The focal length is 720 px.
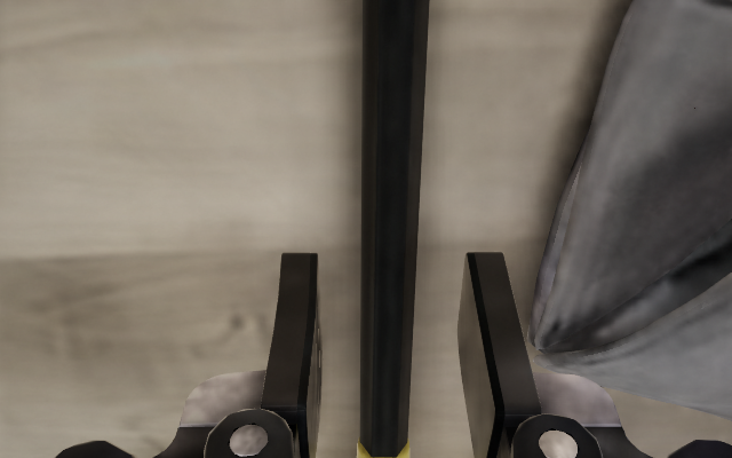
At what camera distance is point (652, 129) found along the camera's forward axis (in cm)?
13.2

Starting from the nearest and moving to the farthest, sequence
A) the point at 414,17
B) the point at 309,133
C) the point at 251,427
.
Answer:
the point at 251,427 < the point at 414,17 < the point at 309,133

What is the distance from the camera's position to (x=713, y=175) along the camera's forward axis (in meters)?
0.133

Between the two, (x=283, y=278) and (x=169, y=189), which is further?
(x=169, y=189)

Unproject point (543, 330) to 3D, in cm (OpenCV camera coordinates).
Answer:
(3.8, 2.2, 15.4)

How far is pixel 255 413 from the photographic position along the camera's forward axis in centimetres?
9.9

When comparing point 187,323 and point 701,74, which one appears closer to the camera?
point 701,74

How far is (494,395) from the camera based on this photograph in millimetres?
105

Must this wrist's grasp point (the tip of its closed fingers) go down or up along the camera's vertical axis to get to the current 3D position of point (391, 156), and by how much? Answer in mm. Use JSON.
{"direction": "up", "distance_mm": 26}

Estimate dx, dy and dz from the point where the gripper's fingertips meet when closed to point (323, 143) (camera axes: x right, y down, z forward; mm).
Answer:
(-14, -30, 7)

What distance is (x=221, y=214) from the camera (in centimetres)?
15.5

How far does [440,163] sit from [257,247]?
0.045 m

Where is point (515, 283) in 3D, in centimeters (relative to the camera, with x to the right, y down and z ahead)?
(3.4, 1.2, 16.3)

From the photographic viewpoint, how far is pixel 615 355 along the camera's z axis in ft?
0.439

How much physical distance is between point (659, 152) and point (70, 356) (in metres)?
0.142

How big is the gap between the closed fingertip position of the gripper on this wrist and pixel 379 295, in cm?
0.9

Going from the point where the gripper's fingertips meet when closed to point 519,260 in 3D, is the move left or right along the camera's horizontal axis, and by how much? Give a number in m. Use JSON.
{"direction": "right", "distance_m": 0.029}

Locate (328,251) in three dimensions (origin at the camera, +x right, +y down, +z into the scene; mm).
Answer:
(-8, 5, 159)

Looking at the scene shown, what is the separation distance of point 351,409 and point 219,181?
0.229ft

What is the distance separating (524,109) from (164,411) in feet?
0.385

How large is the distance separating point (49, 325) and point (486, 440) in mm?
113

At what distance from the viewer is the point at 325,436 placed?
188 millimetres

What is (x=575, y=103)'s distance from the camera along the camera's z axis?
0.464 ft

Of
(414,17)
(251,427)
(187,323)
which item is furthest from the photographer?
(187,323)

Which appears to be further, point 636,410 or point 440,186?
point 636,410

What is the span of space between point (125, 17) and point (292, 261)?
0.184 ft

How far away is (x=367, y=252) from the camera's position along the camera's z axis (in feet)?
0.477
